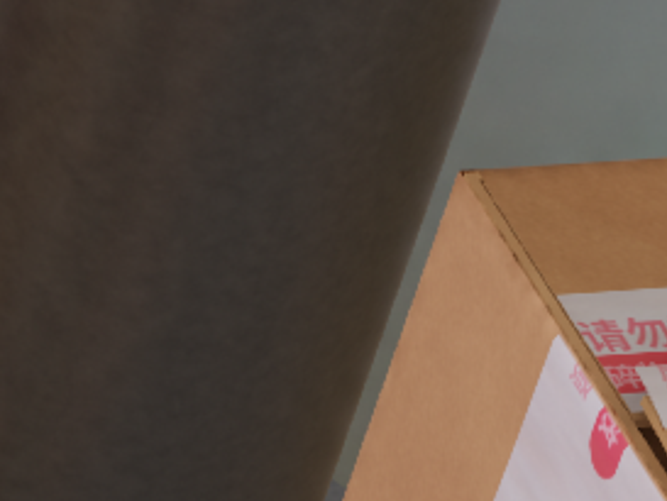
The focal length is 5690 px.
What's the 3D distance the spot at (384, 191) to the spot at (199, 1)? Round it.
About 0.1 m.
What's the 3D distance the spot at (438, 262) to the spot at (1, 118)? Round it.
About 0.5 m.
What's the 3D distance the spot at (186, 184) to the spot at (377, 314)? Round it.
About 0.1 m.
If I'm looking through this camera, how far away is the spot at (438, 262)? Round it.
It's roughly 1.1 m from the lens.
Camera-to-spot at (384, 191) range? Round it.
Close to 1.6 m.
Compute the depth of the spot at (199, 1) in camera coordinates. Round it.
Maybe 1.5 m.
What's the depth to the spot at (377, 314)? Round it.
Maybe 1.7 m.
